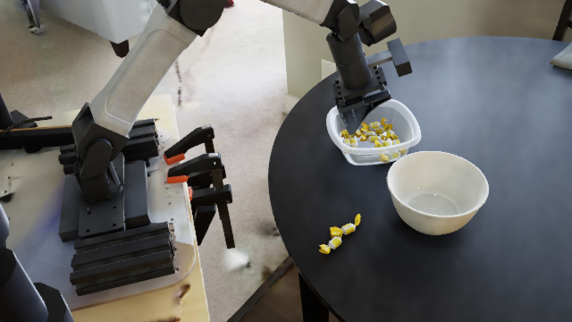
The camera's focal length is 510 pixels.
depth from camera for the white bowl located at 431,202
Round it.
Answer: It's about 91 cm away.
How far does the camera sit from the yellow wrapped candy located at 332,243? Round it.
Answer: The depth is 85 cm.
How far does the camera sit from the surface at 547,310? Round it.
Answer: I'd estimate 74 cm.
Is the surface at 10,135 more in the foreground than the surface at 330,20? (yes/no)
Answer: no
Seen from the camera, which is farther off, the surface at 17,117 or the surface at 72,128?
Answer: The surface at 17,117.
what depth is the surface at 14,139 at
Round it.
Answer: Roughly 101 cm.
